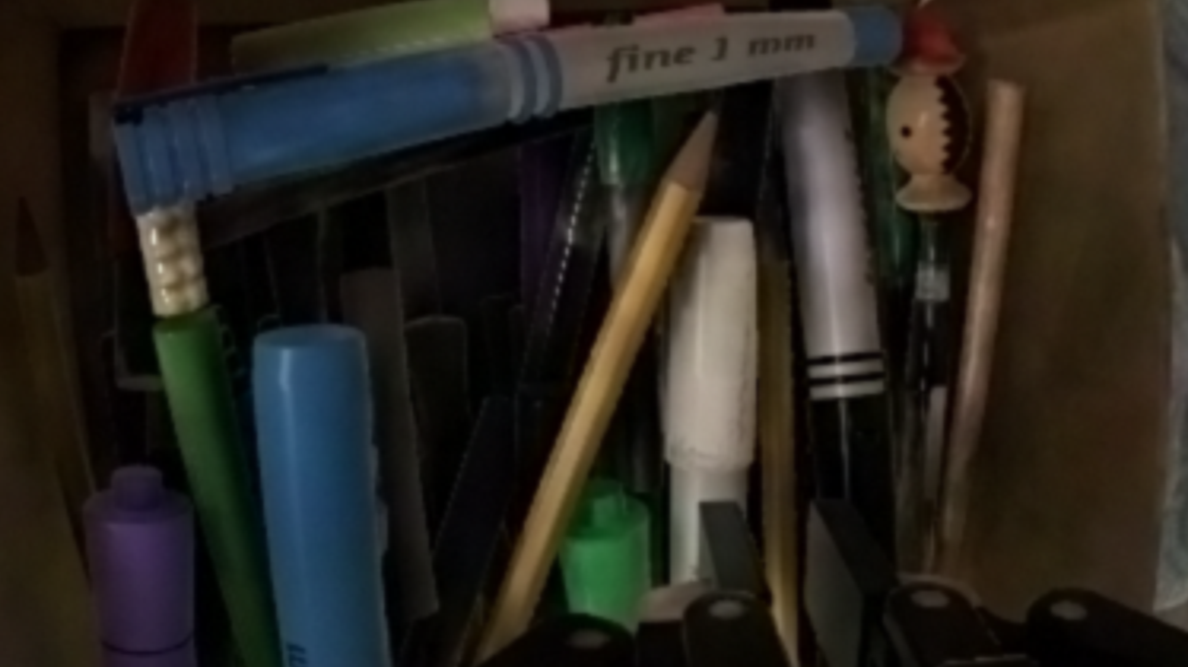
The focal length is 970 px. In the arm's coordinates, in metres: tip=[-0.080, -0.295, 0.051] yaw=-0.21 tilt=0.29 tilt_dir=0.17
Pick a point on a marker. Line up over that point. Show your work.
Marker: at (837, 366)
Where the gripper would land: (734, 526)
Gap right in the picture ≈ 0.021 m
Gap up in the picture ≈ 0.030 m
Picture right, in the arm's axes = (cos(yaw), sin(yaw)) = (cos(-0.21), sin(-0.21)) = (0.978, -0.208)
Picture up, in the arm's axes = (-sin(yaw), cos(yaw)) = (0.208, 0.978)
Move = gap right × picture right + gap up × picture up = 0.021 × (0.978, -0.208) + 0.030 × (0.208, 0.978) = (0.027, 0.025) m
Goal = tip + move = (-0.080, -0.295) + (0.027, 0.025) = (-0.053, -0.270) m
Length of the move = √(0.027² + 0.025²) = 0.037 m
Lined up to begin with (within 0.02 m)? 0.037 ≥ 0.02, so no
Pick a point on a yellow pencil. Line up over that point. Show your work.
Yellow pencil: at (611, 370)
Where the gripper would land: (734, 526)
Gap right in the picture ≈ -0.025 m
Gap up in the picture ≈ 0.032 m
Picture right, in the arm's axes = (cos(yaw), sin(yaw)) = (cos(-0.21), sin(-0.21)) = (0.978, -0.208)
Picture up, in the arm's axes = (-sin(yaw), cos(yaw)) = (0.208, 0.978)
Move = gap right × picture right + gap up × picture up = -0.025 × (0.978, -0.208) + 0.032 × (0.208, 0.978) = (-0.018, 0.036) m
Goal = tip + move = (-0.080, -0.295) + (-0.018, 0.036) = (-0.098, -0.259) m
Length of the move = √((-0.018)² + 0.036²) = 0.040 m
Lined up to begin with (within 0.02 m)? 0.040 ≥ 0.02, so no
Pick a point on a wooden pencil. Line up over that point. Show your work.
Wooden pencil: at (989, 274)
Where the gripper would land: (734, 526)
Gap right in the picture ≈ 0.050 m
Gap up in the picture ≈ 0.048 m
Picture right, in the arm's axes = (cos(yaw), sin(yaw)) = (cos(-0.21), sin(-0.21)) = (0.978, -0.208)
Picture up, in the arm's axes = (-sin(yaw), cos(yaw)) = (0.208, 0.978)
Move = gap right × picture right + gap up × picture up = 0.050 × (0.978, -0.208) + 0.048 × (0.208, 0.978) = (0.059, 0.037) m
Goal = tip + move = (-0.080, -0.295) + (0.059, 0.037) = (-0.021, -0.258) m
Length of the move = √(0.059² + 0.037²) = 0.070 m
Lined up to begin with (within 0.02 m)? 0.070 ≥ 0.02, so no
